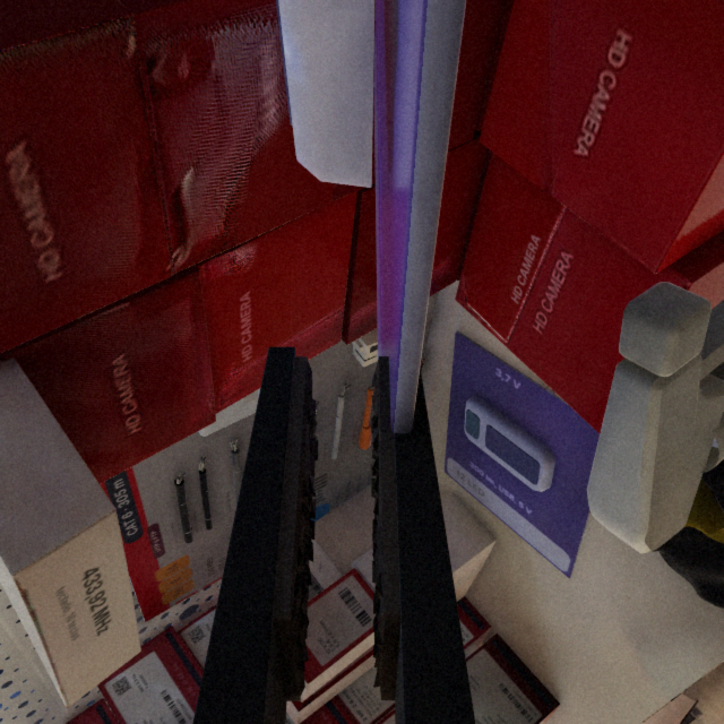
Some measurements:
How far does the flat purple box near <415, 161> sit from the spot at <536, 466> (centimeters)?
Going straight from the spot at <536, 466> to the flat purple box near <415, 161> covers 60.0 cm.

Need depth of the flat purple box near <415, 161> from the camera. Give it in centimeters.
The flat purple box near <415, 161> has a depth from the camera of 6.7 cm.

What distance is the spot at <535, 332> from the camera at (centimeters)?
The camera sees the spot at <535, 332> at a depth of 44.5 cm.

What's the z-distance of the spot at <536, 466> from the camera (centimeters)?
Measured from the camera, the spot at <536, 466> is 64.2 cm away.

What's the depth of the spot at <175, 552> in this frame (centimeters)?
The spot at <175, 552> lies at roughly 72.4 cm from the camera.

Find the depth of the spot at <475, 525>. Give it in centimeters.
From the viewpoint of this photo, the spot at <475, 525> is 78.2 cm away.

